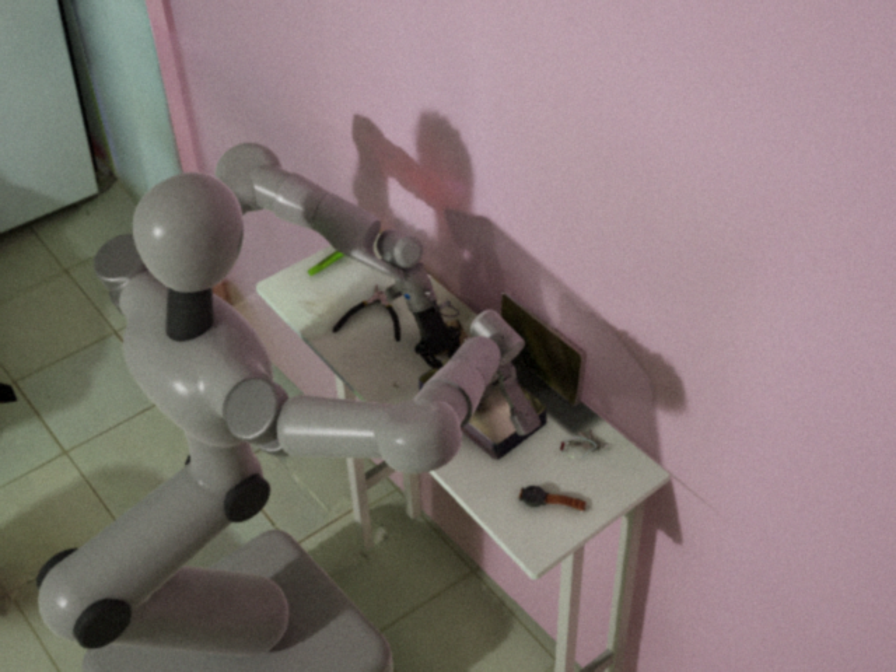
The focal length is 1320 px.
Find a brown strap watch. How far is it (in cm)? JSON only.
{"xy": [534, 492], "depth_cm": 237.9}
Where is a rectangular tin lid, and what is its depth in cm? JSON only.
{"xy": [548, 352], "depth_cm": 252.0}
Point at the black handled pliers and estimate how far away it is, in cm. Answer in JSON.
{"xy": [354, 310], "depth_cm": 271.6}
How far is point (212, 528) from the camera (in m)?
2.500
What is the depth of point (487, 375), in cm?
215.0
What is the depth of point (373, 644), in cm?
293.7
